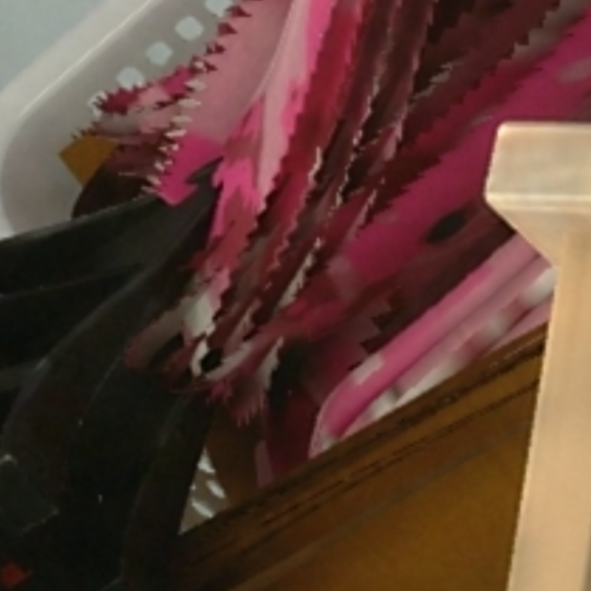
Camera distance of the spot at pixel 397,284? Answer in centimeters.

116.5 cm.

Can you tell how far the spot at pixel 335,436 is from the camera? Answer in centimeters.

115.1 cm.

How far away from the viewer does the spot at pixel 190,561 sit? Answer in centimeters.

113.1 cm.

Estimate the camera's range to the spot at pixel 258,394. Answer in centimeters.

115.5 cm.

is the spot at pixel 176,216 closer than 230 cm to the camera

Yes.

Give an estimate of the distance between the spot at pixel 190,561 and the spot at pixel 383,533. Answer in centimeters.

4.8 cm.

